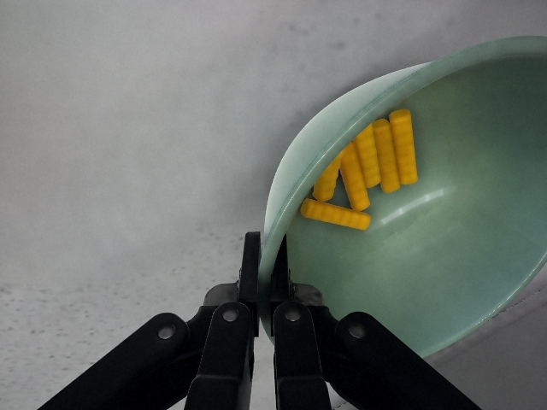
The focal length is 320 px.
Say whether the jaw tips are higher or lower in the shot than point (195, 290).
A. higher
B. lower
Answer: A.
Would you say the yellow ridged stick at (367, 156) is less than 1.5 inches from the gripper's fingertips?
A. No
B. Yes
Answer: A.
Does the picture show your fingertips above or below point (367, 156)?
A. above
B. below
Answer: B.
